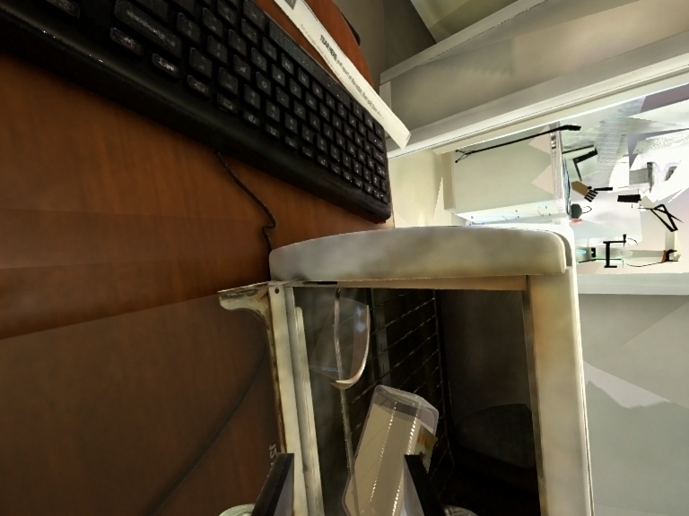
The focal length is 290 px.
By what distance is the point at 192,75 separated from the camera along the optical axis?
183 mm

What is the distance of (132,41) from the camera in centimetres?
15.5

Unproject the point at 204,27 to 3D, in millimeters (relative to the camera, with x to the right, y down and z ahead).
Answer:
(-94, -155, 194)

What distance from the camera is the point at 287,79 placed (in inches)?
10.04

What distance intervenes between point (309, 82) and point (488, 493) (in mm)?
472

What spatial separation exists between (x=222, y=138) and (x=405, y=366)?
0.328 m

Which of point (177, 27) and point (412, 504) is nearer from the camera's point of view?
point (412, 504)

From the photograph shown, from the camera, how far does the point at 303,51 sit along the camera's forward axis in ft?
0.921

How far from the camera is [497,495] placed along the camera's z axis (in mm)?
316

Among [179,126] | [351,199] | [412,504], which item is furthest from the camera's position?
[351,199]

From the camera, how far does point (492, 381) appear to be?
0.334 m

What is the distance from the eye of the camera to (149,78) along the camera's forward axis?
0.533 ft

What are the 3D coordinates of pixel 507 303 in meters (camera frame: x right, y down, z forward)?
(0.179, 0.050, 0.317)

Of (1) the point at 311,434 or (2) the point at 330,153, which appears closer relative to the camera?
(1) the point at 311,434

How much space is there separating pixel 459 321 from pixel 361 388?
0.475 feet

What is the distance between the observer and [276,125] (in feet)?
0.771

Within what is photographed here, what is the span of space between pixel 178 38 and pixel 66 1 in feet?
0.172
